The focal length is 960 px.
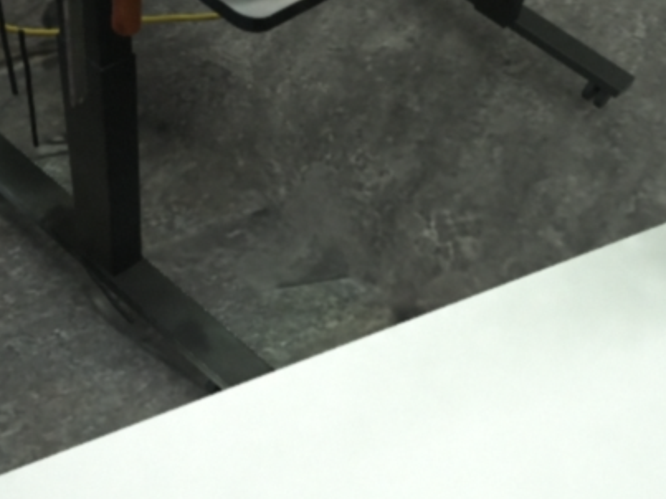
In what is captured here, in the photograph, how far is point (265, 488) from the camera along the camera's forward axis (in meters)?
0.44

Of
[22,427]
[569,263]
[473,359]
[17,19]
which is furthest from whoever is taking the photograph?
[17,19]

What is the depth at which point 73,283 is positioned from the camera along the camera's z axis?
57.36 inches

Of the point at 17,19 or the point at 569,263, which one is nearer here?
the point at 569,263

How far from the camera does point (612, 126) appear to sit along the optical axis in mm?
1874

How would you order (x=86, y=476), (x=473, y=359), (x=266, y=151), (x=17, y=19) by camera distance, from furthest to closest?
(x=17, y=19), (x=266, y=151), (x=473, y=359), (x=86, y=476)

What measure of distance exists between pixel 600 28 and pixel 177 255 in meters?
1.11

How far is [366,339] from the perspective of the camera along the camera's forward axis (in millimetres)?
498

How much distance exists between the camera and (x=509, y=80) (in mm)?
1917

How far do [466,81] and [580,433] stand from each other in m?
1.48

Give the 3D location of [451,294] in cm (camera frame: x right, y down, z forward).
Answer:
(19.2, 7.3, 154.4)

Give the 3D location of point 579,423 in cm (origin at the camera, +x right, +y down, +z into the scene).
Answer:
(12.5, 8.9, 48.3)

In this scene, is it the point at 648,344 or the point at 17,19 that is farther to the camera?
the point at 17,19

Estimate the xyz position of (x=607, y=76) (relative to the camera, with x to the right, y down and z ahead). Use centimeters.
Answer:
(52.7, -33.3, 182.4)

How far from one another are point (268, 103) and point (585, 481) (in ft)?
4.53

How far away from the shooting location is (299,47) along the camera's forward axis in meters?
1.88

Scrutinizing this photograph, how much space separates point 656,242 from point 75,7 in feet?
1.78

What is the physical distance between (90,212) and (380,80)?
74.4 centimetres

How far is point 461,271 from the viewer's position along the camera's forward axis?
5.177 ft

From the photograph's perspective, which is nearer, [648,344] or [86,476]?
[86,476]

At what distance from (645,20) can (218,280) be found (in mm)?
1217

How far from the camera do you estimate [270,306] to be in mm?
1479

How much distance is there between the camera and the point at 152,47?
5.968 ft
